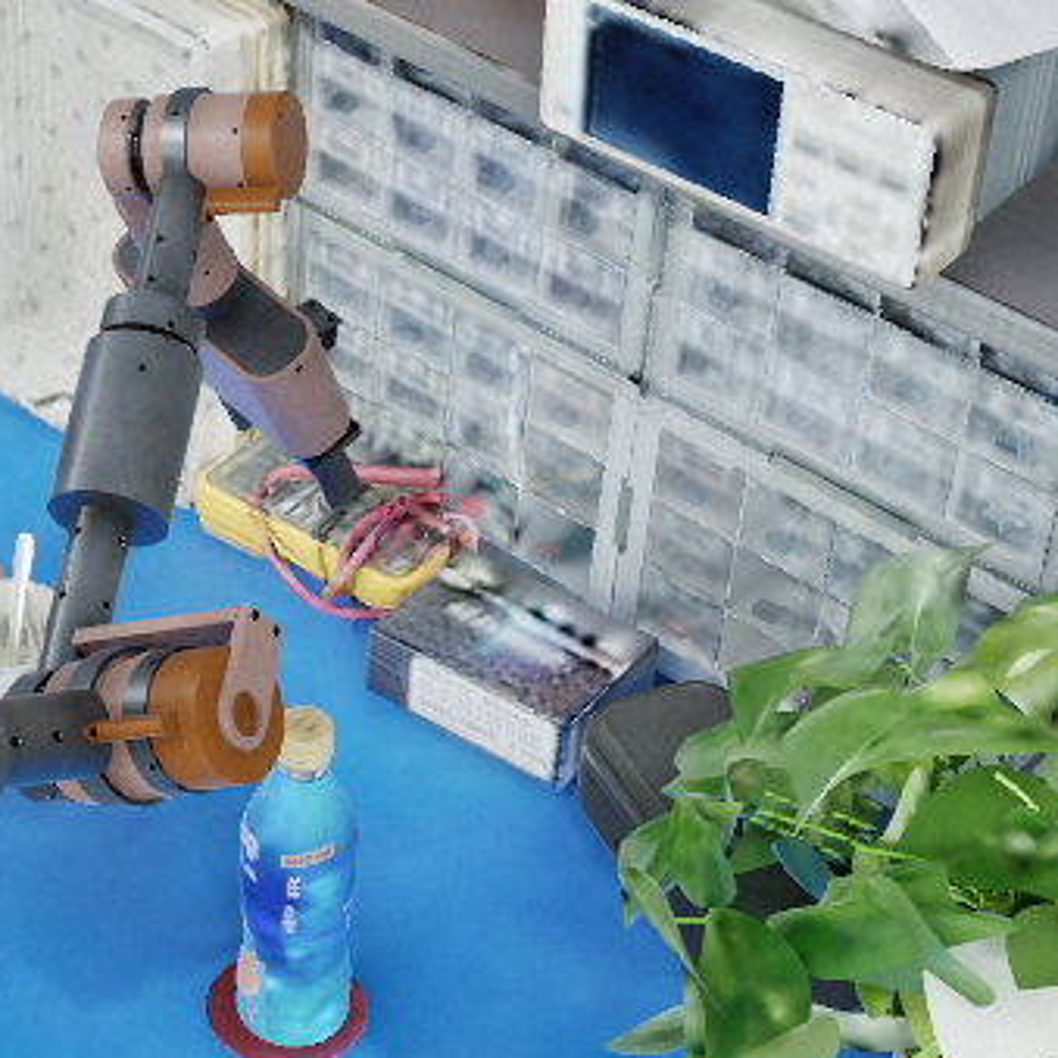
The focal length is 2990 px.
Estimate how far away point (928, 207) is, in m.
1.291
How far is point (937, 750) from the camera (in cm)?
139.2
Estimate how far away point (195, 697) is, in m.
1.294
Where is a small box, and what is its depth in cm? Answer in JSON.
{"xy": [504, 697], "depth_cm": 174.1}
